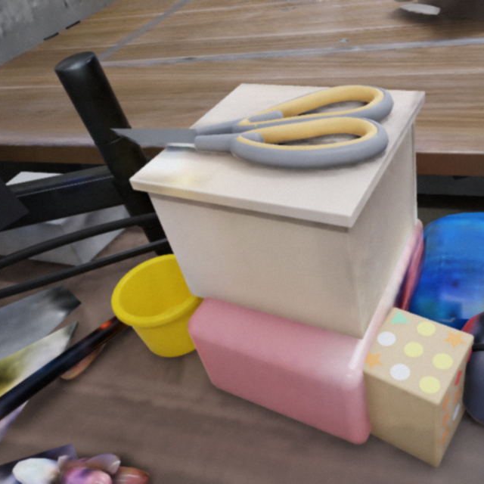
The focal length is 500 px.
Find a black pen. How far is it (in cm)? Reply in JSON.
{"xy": [43, 379], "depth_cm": 39.8}
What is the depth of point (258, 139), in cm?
29.6
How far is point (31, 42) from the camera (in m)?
0.988
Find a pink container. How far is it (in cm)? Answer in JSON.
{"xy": [296, 386], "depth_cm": 32.5}
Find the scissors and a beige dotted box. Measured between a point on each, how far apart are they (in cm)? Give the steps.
Scissors: at (259, 130), depth ≈ 30.2 cm
Beige dotted box: at (411, 407), depth ≈ 29.4 cm
Difference across the image ≈ 18.6 cm
Depth difference = 30.2 − 29.4 = 0.8 cm
Distance = √(difference across the image² + depth difference²) = √(18.6² + 0.8²) = 18.6 cm
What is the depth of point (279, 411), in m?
0.362
